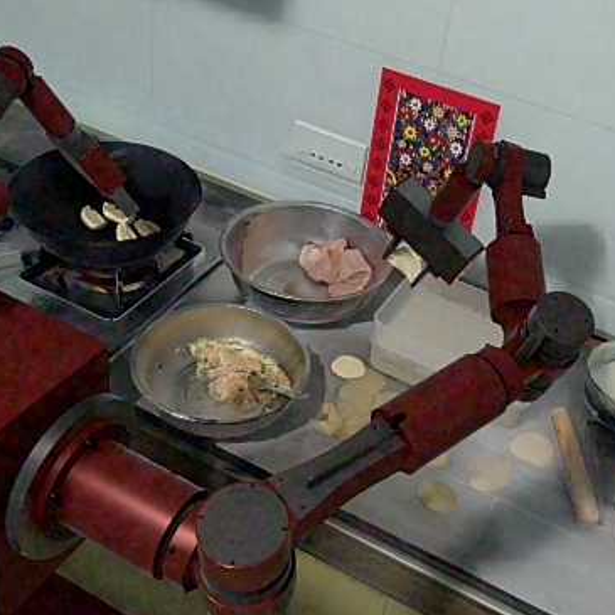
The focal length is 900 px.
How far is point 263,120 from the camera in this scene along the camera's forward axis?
173.4 centimetres

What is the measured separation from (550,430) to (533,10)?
0.665 metres

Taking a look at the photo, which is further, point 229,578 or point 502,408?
point 502,408

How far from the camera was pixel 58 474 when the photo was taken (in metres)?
0.889

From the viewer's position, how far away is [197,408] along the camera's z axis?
1380mm

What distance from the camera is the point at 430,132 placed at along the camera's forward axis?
155.4 centimetres

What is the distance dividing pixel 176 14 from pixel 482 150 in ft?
2.696

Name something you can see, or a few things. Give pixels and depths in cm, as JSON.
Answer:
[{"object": "wooden rolling pin", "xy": [572, 455], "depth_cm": 133.9}, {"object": "steel filling bowl", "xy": [167, 391], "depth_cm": 139.3}]

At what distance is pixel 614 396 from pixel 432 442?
683 mm

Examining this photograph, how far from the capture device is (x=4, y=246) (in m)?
1.682

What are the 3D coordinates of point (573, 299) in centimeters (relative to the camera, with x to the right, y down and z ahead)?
(28.3, -0.9, 93.5)

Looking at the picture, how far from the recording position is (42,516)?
897 mm

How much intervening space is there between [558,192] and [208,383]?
664 millimetres

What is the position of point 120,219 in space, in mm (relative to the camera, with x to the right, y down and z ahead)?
(-342, -164, 1667)

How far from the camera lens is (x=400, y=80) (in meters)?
1.532

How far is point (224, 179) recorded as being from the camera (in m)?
1.858
